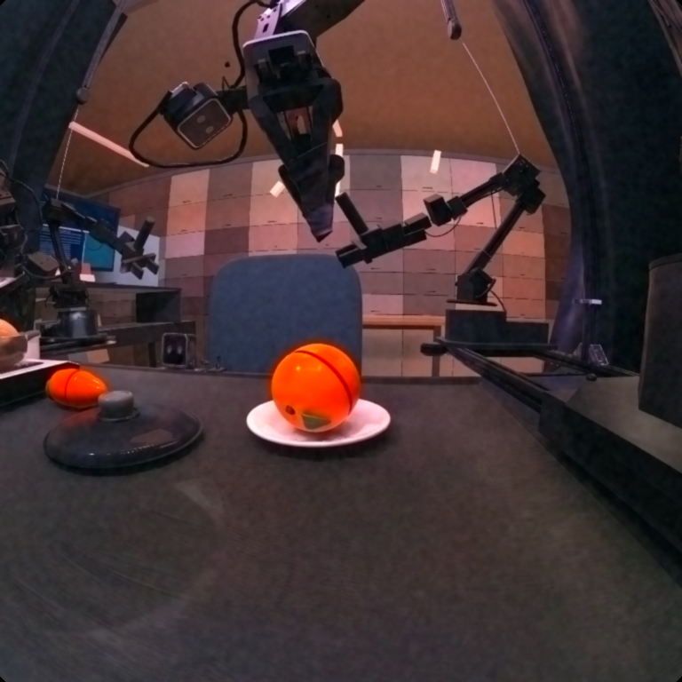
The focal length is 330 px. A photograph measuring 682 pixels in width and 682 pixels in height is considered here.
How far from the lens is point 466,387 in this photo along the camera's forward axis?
1.134ft

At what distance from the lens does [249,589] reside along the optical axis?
8.2 centimetres

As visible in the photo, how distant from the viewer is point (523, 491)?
0.133m

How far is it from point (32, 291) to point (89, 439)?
0.485 meters

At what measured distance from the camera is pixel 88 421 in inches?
6.71

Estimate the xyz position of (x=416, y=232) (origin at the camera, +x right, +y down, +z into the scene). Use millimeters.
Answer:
(133, -193, 553)

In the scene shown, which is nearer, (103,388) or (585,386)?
(585,386)

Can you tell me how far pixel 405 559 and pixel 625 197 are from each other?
18.24 inches

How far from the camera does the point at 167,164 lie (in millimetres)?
258

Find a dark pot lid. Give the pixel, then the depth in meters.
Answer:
(145, 428), 0.174 meters

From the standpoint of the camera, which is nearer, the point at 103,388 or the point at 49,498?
the point at 49,498

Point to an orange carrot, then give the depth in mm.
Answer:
[58,390], 217 mm

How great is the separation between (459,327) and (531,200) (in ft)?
1.018

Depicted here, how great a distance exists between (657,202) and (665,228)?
0.033 meters

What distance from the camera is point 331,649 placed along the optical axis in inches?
2.37

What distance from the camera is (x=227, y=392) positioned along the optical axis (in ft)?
1.068

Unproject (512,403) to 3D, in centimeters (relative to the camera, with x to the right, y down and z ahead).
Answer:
(16.4, 6.0, 28.2)

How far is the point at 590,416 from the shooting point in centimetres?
11.2

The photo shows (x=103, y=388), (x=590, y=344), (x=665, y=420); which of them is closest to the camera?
(x=665, y=420)

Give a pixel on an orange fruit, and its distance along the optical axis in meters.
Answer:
[315,383], 0.192 meters
